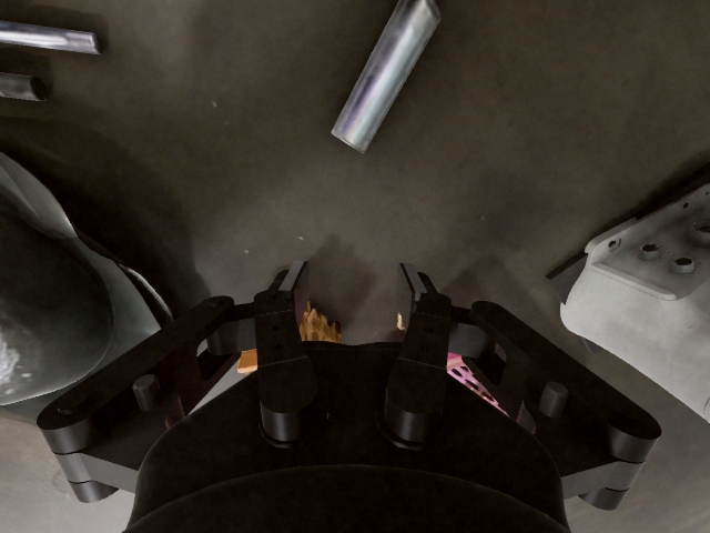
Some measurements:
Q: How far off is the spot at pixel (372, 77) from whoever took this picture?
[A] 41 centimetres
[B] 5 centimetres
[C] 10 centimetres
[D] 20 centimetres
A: [D]
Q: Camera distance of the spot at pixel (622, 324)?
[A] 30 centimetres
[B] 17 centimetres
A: [A]
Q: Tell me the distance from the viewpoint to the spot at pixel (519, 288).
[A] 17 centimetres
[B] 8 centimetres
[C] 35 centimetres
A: [C]
